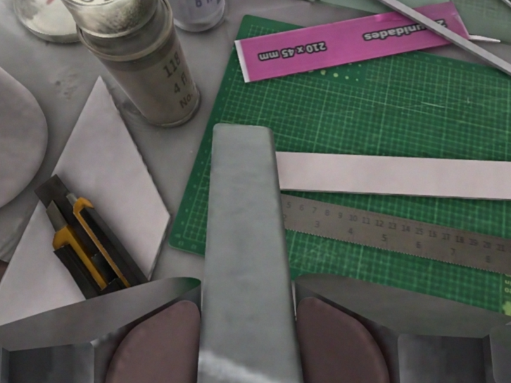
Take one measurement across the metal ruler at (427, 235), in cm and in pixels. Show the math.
Real size ≈ 2.7 cm
Opposite edges: (424, 257), (430, 223)
Apparent size = √((430 − 424)² + (257 − 223)²) = 35 px
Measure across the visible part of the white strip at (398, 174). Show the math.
Real size ≈ 3.1 cm
Opposite edges: (397, 195), (399, 157)
Apparent size = √((399 − 397)² + (195 − 157)²) = 38 px
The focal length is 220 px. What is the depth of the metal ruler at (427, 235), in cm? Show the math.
Distance = focal length × real size / apparent size = 220 × 2.7 / 35 = 17.0 cm
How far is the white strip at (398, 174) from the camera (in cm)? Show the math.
Distance = focal length × real size / apparent size = 220 × 3.1 / 38 = 17.9 cm
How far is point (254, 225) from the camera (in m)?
0.091
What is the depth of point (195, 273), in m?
0.166
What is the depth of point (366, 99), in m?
0.192
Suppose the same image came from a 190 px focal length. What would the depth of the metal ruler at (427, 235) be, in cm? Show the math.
Distance = focal length × real size / apparent size = 190 × 2.7 / 35 = 14.7 cm
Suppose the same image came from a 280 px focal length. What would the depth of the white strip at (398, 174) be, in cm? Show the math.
Distance = focal length × real size / apparent size = 280 × 3.1 / 38 = 22.8 cm
